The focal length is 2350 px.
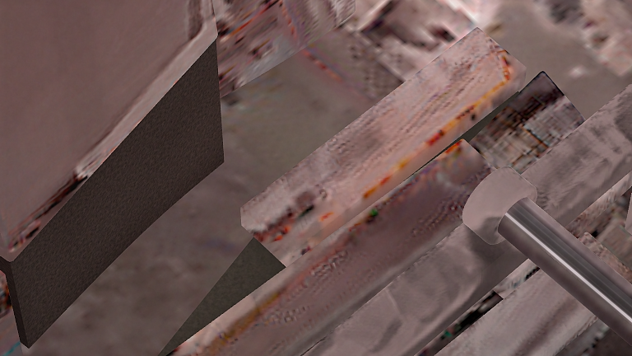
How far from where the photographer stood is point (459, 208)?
177.9 cm

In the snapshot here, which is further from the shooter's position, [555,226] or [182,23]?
[182,23]

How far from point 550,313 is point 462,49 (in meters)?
0.248

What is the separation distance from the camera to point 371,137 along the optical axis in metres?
1.816

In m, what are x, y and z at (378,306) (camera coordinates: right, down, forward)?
(0.041, 0.083, 1.512)

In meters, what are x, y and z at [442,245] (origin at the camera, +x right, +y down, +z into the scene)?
(0.083, 0.044, 1.537)

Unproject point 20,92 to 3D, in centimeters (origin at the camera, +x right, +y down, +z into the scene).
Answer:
(-26.6, -7.6, 210.7)

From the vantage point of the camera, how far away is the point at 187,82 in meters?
2.385

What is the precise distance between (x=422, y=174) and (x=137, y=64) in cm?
54.4

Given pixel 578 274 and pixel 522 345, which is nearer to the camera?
pixel 578 274

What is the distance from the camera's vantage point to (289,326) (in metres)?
1.723

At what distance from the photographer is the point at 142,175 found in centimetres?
240.7

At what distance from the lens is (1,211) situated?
7.135 feet

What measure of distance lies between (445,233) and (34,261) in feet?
2.089

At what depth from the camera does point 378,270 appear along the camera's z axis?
1749 mm

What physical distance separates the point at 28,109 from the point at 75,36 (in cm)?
7.9

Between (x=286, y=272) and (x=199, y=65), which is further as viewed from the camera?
(x=199, y=65)

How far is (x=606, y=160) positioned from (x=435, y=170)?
0.247 meters

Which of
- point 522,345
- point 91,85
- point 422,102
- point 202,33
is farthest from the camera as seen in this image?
point 202,33

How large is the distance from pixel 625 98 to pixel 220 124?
0.964 meters

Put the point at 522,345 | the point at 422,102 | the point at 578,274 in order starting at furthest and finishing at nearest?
the point at 422,102 > the point at 522,345 > the point at 578,274

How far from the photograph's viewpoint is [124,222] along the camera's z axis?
2.427 metres

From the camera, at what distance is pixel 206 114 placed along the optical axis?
8.105ft
